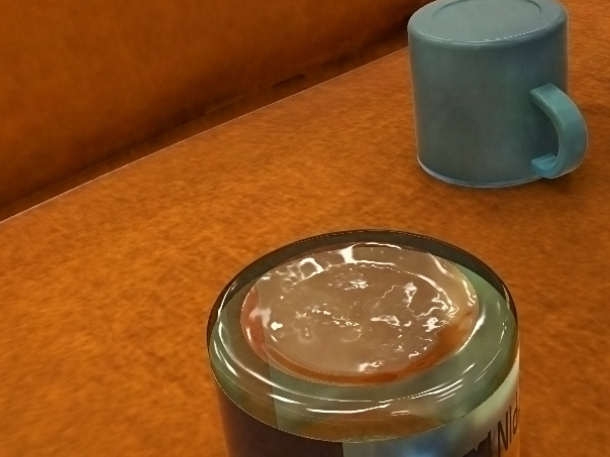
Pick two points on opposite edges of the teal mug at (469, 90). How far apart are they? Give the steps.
True size ≈ 7.9 cm
Edges: (413, 96), (568, 81)
Size in pixels = √((568 - 413)² + (96 - 81)²) = 156 px
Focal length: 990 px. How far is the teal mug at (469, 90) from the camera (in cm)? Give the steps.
Depth = focal length × true size / size in pixels = 990 × 7.9 / 156 = 50.1 cm
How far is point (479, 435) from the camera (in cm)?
24.6
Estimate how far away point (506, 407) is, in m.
0.25
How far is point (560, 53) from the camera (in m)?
0.50
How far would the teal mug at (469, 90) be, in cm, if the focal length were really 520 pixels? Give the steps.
Depth = focal length × true size / size in pixels = 520 × 7.9 / 156 = 26.3 cm
